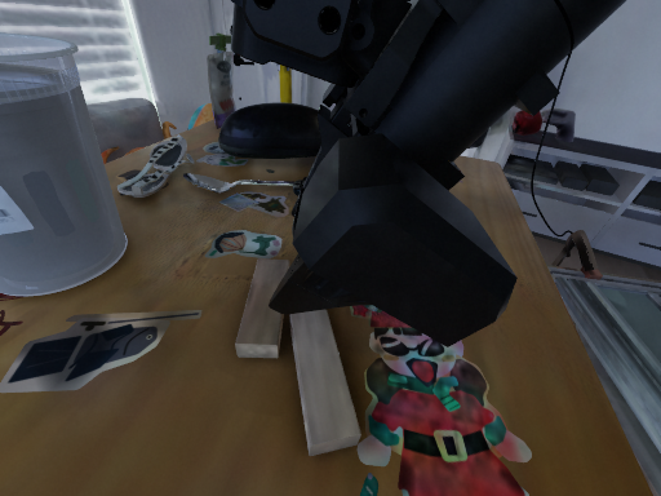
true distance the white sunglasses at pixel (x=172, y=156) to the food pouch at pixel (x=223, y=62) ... 203 mm
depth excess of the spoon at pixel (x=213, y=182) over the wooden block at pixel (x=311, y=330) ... 157 mm
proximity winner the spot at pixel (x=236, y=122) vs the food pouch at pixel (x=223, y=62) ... the spot at pixel (x=236, y=122)
